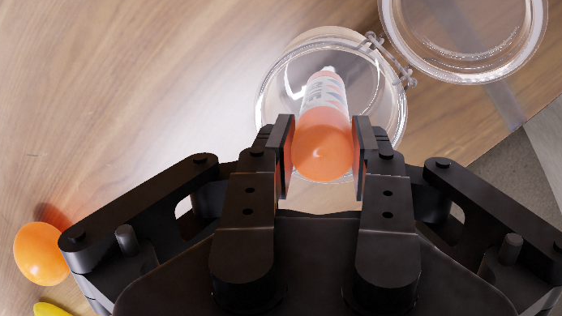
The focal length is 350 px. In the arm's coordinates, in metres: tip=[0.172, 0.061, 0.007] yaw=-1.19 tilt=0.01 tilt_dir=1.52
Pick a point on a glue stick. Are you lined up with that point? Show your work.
Glue stick: at (324, 91)
Going straight down, the gripper lands at: (325, 103)
Gap right in the picture ≈ 0.000 m
Gap up in the picture ≈ 0.011 m
Picture right, in the arm's axes = (cos(yaw), sin(yaw)) = (cos(-1.19), sin(-1.19)) = (0.372, -0.928)
Picture up, in the arm's axes = (-sin(yaw), cos(yaw)) = (0.928, 0.372)
Move = gap right × picture right + gap up × picture up = 0.000 × (0.372, -0.928) + 0.011 × (0.928, 0.372) = (0.010, 0.004) m
Target = tip + move = (0.172, 0.061) + (0.010, 0.004) = (0.182, 0.065) m
Distance to move = √(0.010² + 0.004²) = 0.011 m
Lined up (within 0.02 m)? 0.011 < 0.02, so yes
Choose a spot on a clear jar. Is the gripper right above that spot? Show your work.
Clear jar: at (474, 10)
Going straight down, the gripper lands at: (325, 103)
Gap right in the picture ≈ 0.071 m
Gap up in the picture ≈ 0.059 m
Picture right, in the arm's axes = (cos(yaw), sin(yaw)) = (cos(-1.19), sin(-1.19)) = (0.372, -0.928)
Picture up, in the arm's axes = (-sin(yaw), cos(yaw)) = (0.928, 0.372)
Move = gap right × picture right + gap up × picture up = 0.071 × (0.372, -0.928) + 0.059 × (0.928, 0.372) = (0.081, -0.044) m
Target = tip + move = (0.172, 0.061) + (0.081, -0.044) = (0.253, 0.017) m
Distance to move = √(0.081² + (-0.044)²) = 0.092 m
Lined up (within 0.02 m)? 0.092 ≥ 0.02, so no
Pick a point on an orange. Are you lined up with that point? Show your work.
Orange: at (30, 259)
Going straight down, the gripper lands at: (325, 103)
Gap right in the picture ≈ -0.309 m
Gap up in the picture ≈ -0.166 m
Picture right, in the arm's axes = (cos(yaw), sin(yaw)) = (cos(-1.19), sin(-1.19)) = (0.372, -0.928)
Picture up, in the arm's axes = (-sin(yaw), cos(yaw)) = (0.928, 0.372)
Move = gap right × picture right + gap up × picture up = -0.309 × (0.372, -0.928) + (-0.166) × (0.928, 0.372) = (-0.269, 0.225) m
Target = tip + move = (0.172, 0.061) + (-0.269, 0.225) = (-0.097, 0.286) m
Distance to move = √((-0.269)² + 0.225²) = 0.351 m
Lined up (within 0.02 m)? 0.351 ≥ 0.02, so no
